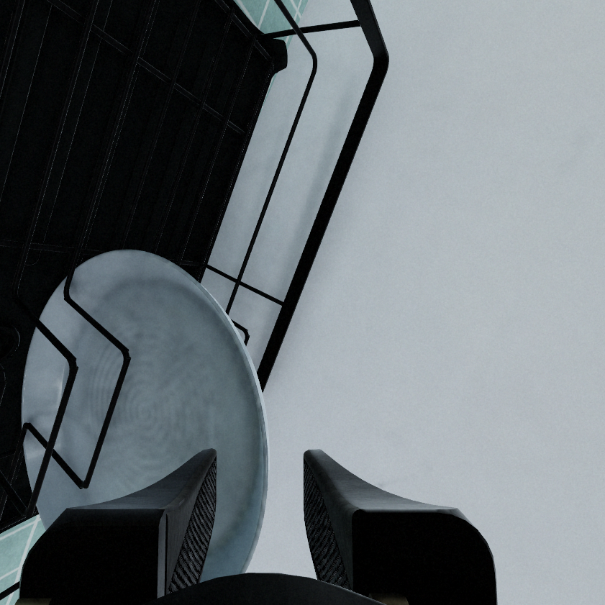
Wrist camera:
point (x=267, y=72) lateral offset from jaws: 0.5 cm right
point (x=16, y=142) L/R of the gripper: left
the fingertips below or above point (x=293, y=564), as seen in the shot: above
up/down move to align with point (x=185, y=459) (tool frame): 2.0 cm down
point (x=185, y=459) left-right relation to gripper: left
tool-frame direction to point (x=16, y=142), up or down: up
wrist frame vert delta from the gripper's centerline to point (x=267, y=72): 25.0 cm up
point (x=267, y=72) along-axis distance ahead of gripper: 13.6 cm
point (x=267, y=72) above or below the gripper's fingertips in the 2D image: above
